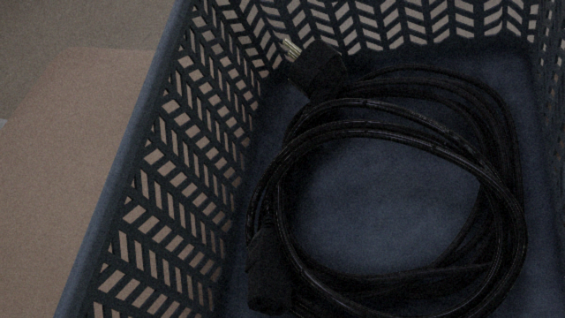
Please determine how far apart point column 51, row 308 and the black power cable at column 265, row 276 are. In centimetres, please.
20
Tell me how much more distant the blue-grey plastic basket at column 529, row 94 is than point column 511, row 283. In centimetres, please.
9
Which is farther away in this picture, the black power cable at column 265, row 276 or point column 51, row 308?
point column 51, row 308
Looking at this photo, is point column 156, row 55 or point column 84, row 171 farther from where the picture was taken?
point column 84, row 171
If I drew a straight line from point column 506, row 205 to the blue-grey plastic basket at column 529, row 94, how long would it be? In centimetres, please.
11
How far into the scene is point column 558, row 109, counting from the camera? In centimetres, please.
26
